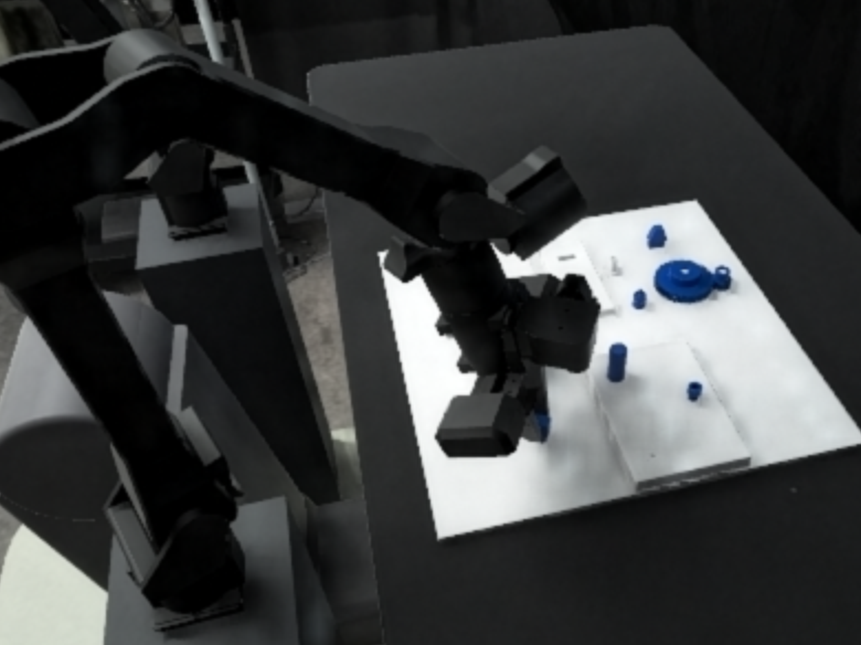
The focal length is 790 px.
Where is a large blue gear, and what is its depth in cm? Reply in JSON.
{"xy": [703, 283], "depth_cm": 83.3}
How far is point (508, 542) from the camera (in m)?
0.641
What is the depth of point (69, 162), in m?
0.341
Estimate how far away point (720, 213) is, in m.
0.947
